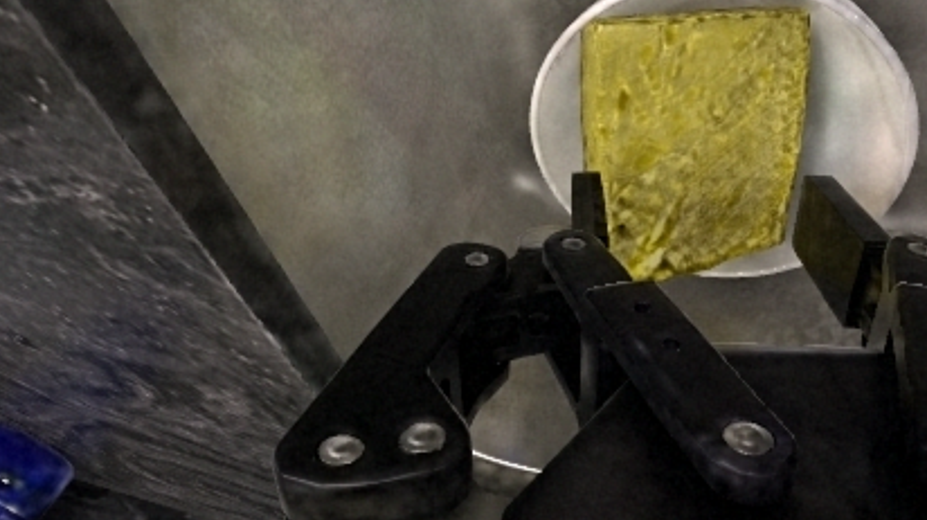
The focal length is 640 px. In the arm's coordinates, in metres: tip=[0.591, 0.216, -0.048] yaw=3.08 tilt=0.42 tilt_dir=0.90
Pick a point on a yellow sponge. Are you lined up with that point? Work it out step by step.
Yellow sponge: pixel (732, 91)
Going straight down, the gripper lands at: (711, 110)
Gap right in the picture ≈ 0.005 m
Gap up in the picture ≈ 0.004 m
Picture right, in the arm's axes = (cos(yaw), sin(yaw)) = (cos(3.08), sin(3.08)) = (-0.998, 0.062)
Picture up, in the arm's axes = (-sin(yaw), cos(yaw)) = (-0.062, -0.998)
Move = gap right × picture right + gap up × picture up = 0.005 × (-0.998, 0.062) + 0.004 × (-0.062, -0.998) = (-0.005, -0.004) m
Target = tip + move = (0.591, 0.216) + (-0.005, -0.004) = (0.586, 0.212) m
Distance to move = √((-0.005)² + (-0.004)²) = 0.006 m
Lined up (within 0.02 m)? 0.006 < 0.02, so yes
